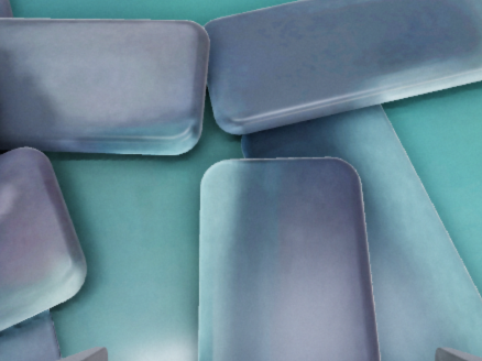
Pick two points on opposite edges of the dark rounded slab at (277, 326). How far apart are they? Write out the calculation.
Actual span: about 5.4 cm
Edge pixels: (199, 326), (377, 326)
Span in the image = 377 - 199 = 178 px
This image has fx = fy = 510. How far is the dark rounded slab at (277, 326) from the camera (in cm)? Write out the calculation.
Depth = focal length * actual span / span in the image = 510 * 5.4 / 178 = 15.5 cm
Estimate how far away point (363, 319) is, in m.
0.156
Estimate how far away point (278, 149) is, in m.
0.184
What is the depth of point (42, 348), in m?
0.166
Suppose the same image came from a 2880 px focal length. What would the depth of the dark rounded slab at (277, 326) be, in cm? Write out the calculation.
Depth = focal length * actual span / span in the image = 2880 * 5.4 / 178 = 87.4 cm
